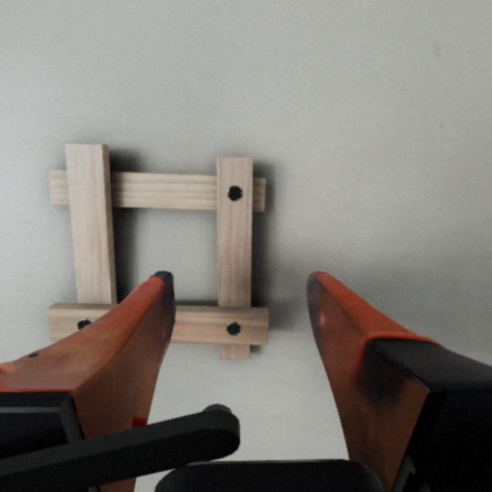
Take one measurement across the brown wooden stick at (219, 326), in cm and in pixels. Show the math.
Real size ≈ 1.9 cm
Opposite edges: (219, 306), (219, 344)
Size in pixels = 344 - 306 = 38 px
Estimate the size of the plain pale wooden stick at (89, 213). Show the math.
Real size ≈ 8.0 cm
Opposite edges: (86, 143), (95, 303)
Size in pixels = sqrt((95 - 86)^2 + (303 - 143)^2) = 160 px
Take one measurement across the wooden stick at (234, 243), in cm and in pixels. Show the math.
Real size ≈ 7.7 cm
Opposite edges: (234, 156), (234, 306)
Size in pixels = 306 - 156 = 150 px
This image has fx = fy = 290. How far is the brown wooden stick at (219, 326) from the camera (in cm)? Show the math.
Depth = focal length * real size / size in pixels = 290 * 1.9 / 38 = 14.5 cm
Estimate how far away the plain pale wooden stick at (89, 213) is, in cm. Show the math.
Depth = focal length * real size / size in pixels = 290 * 8.0 / 160 = 14.5 cm
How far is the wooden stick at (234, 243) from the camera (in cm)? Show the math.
Depth = focal length * real size / size in pixels = 290 * 7.7 / 150 = 14.9 cm
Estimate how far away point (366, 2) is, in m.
0.152
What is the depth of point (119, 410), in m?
0.066
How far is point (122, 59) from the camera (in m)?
0.150
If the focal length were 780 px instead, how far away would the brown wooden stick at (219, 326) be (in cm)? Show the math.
Depth = focal length * real size / size in pixels = 780 * 1.9 / 38 = 39.0 cm
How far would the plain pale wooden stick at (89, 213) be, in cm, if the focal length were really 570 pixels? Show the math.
Depth = focal length * real size / size in pixels = 570 * 8.0 / 160 = 28.5 cm
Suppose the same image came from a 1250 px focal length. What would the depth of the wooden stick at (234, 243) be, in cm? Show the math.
Depth = focal length * real size / size in pixels = 1250 * 7.7 / 150 = 64.2 cm
